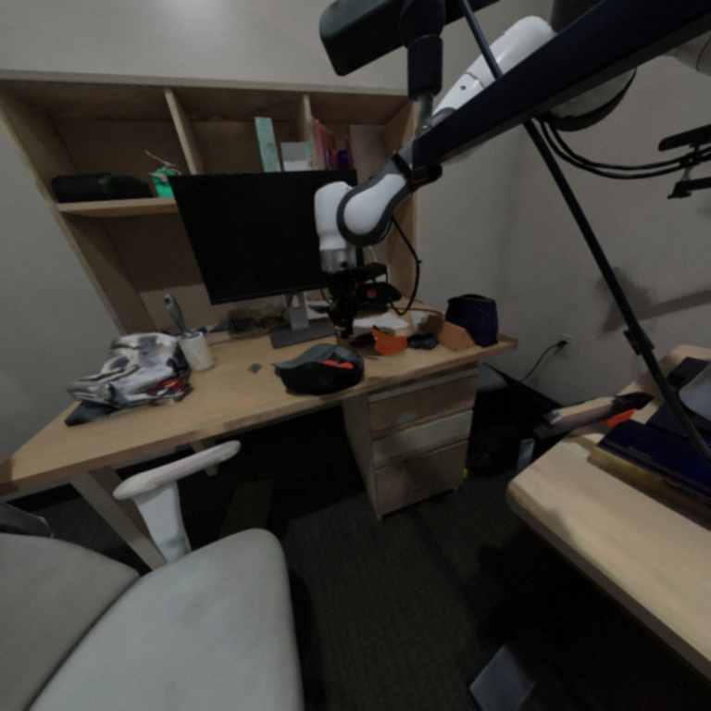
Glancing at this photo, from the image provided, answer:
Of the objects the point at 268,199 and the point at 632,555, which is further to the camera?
the point at 268,199

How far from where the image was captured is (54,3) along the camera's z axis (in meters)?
0.703

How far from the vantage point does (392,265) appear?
1.291 meters

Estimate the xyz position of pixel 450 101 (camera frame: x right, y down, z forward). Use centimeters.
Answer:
(15.5, -41.6, 40.0)

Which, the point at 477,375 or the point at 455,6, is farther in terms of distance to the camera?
the point at 477,375

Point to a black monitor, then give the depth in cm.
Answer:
[254,249], 76.8 cm

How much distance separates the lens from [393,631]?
746 millimetres

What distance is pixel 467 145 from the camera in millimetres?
183

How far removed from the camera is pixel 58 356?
1.030 meters

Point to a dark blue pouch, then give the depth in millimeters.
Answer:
(464, 314), 737 millimeters

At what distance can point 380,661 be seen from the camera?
69.8 cm

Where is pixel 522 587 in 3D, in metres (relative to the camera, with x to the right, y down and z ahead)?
(0.553, 0.767, 0.807)

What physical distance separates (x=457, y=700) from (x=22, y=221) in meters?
1.975

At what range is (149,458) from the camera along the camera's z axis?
1334 millimetres

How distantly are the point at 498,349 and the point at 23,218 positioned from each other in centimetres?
163.7

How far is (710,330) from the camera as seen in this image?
2.798ft

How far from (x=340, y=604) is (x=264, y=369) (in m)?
0.823

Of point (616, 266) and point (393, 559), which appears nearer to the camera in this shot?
point (393, 559)

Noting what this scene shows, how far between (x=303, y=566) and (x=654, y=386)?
1.155 metres
